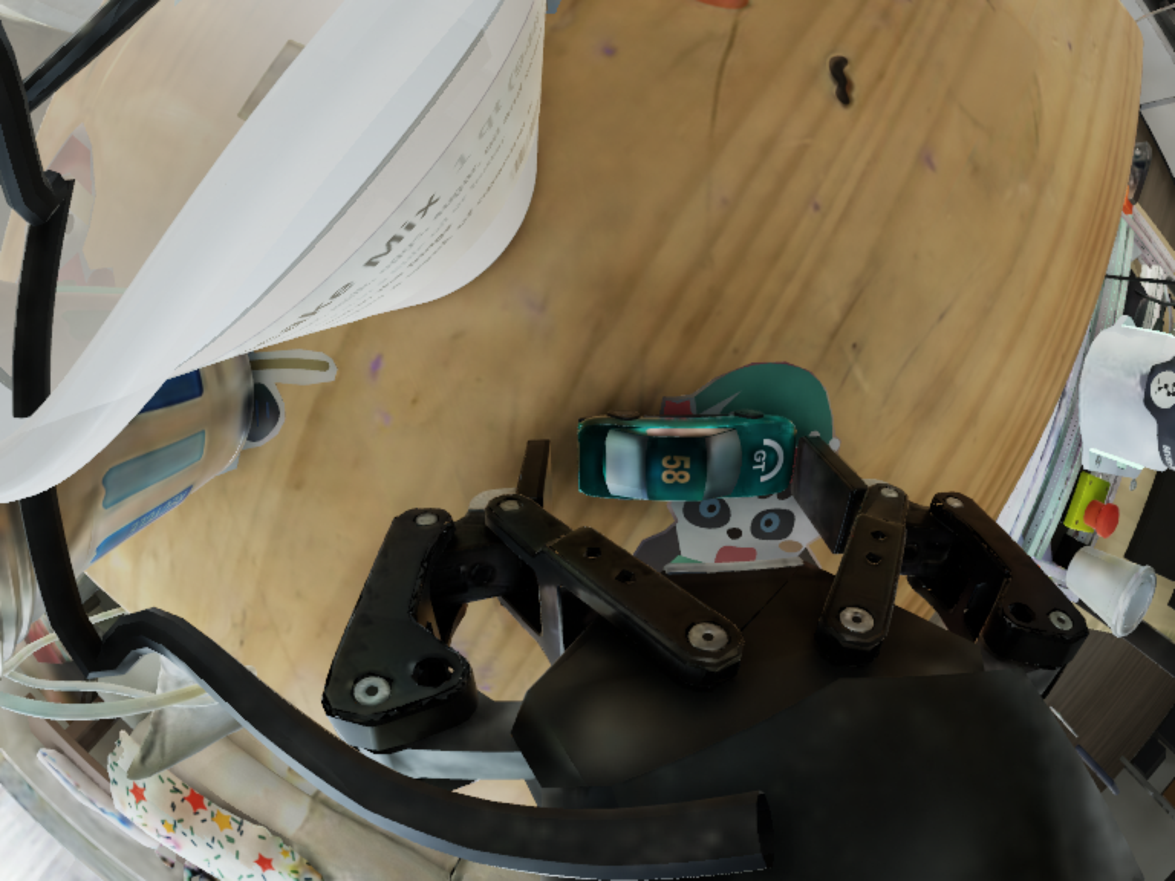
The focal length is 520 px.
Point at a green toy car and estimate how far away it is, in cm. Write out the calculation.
Pixel: (637, 451)
Edges: (685, 414), (686, 500)
Apparent span = sqrt((686 - 685)**2 + (500 - 414)**2) = 86 px
Physical span ~ 2.6 cm
Depth = focal length * physical span / apparent span = 520 * 2.6 / 86 = 15.7 cm
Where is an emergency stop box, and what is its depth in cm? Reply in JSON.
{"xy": [1093, 494], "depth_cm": 40.4}
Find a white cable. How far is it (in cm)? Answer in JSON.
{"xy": [152, 699], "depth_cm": 7.7}
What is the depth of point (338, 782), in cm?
3.3
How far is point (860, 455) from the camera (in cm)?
16.7
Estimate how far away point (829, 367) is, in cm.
15.9
